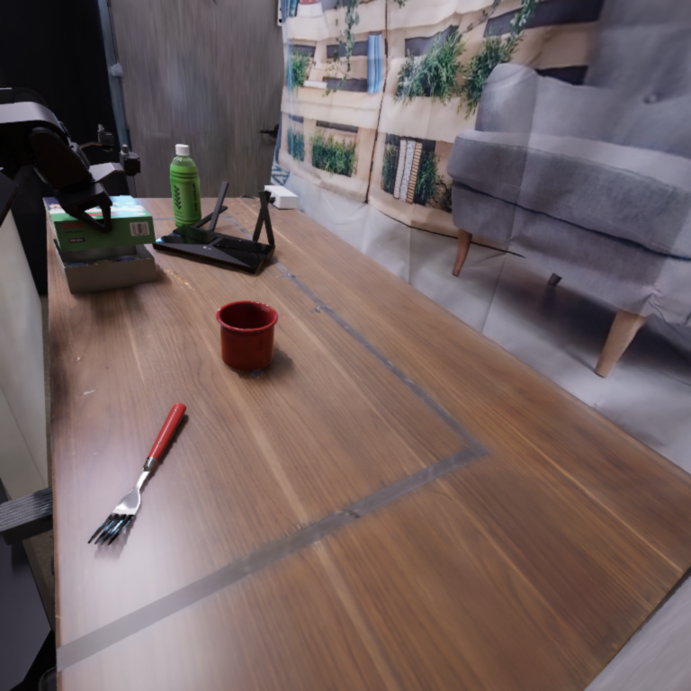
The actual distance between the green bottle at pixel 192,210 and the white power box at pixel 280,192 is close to 0.41 metres.
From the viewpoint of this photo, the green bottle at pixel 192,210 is 1.05 metres away.
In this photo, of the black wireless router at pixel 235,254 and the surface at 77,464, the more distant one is the black wireless router at pixel 235,254.
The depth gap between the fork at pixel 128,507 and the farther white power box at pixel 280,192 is 0.97 metres.
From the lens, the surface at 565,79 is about 0.58 metres away.
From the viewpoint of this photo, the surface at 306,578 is 0.37 metres away.
